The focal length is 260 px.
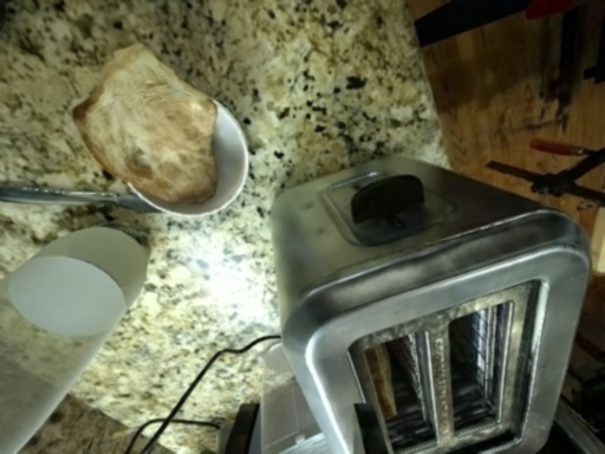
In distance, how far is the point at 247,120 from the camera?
0.864ft

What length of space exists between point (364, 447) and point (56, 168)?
0.34m

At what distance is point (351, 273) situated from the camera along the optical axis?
0.435ft

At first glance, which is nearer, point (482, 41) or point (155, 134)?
point (155, 134)

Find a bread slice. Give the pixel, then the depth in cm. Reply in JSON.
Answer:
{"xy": [134, 103], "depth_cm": 17.9}

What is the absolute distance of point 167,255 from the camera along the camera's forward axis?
31.5cm

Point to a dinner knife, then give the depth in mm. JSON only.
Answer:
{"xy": [34, 194], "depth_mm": 257}

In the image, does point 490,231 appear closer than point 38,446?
Yes

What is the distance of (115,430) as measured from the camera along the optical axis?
41.5 cm

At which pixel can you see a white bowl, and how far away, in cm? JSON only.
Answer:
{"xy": [223, 151], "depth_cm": 26.6}

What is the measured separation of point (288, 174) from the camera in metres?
0.29

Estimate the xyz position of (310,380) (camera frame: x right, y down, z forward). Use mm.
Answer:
(4, 86, 145)

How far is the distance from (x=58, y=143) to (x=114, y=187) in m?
0.06

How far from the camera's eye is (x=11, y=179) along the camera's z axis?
0.838 feet

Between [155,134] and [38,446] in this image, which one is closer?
[155,134]

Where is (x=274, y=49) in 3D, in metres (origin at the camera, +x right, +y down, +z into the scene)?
(-0.026, -0.166, 0.241)

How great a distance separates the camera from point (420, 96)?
27.8 centimetres

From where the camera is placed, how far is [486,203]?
0.15m

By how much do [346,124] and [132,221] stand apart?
0.26m

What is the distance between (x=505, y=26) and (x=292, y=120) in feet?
4.57
